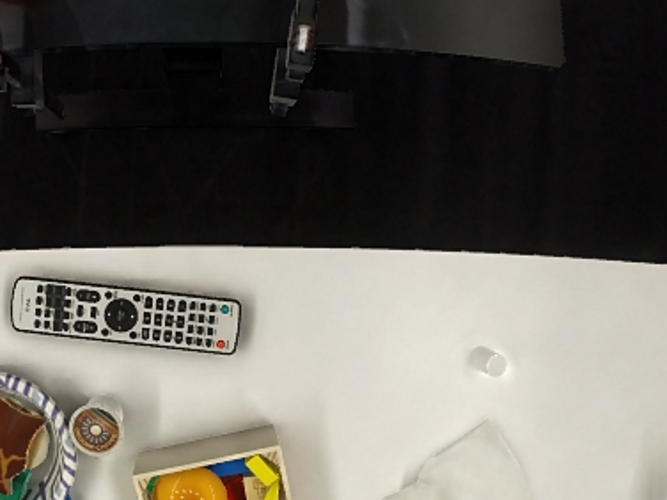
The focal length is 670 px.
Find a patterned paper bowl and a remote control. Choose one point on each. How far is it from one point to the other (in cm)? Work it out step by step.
Patterned paper bowl: pixel (43, 488), depth ≈ 60.1 cm
Remote control: pixel (188, 312), depth ≈ 58.3 cm
Difference across the image ≈ 21.8 cm
Depth difference = 60.1 − 58.3 = 1.8 cm
Distance = √(difference across the image² + depth difference²) = √(21.8² + 1.8²) = 21.9 cm
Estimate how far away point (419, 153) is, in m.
1.34
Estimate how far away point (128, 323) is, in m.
0.58
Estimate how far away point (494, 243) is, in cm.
139.7
